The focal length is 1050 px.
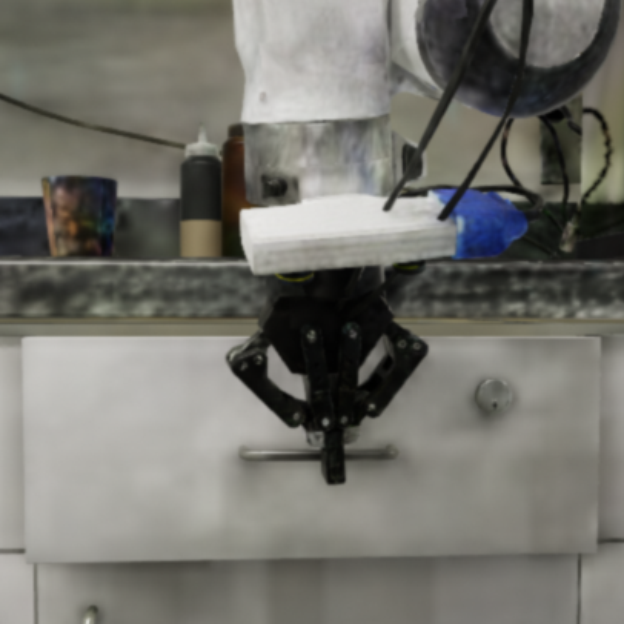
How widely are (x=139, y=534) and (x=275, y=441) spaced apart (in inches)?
4.42

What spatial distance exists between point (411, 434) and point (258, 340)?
5.72 inches

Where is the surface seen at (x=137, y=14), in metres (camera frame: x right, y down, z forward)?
(-0.219, -0.373, 1.351)

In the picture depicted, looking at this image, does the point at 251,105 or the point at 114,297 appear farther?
the point at 114,297

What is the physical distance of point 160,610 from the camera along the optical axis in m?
0.751

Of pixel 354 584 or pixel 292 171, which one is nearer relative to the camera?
pixel 292 171

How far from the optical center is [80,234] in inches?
47.36

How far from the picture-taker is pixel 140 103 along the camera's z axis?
1351 mm

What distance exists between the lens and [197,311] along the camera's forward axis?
0.744 meters

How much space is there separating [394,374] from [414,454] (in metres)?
0.091

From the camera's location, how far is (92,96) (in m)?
1.346

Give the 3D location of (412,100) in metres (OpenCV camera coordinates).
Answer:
(0.130, -0.272, 1.378)

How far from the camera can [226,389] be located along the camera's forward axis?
71.4 centimetres

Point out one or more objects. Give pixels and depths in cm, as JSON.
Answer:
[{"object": "tumbler", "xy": [92, 202], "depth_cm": 120.4}]

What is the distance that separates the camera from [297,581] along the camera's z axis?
75.8 cm

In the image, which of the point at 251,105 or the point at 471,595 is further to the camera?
the point at 471,595

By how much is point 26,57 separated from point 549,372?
2.884 ft

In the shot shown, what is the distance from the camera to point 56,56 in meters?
1.343
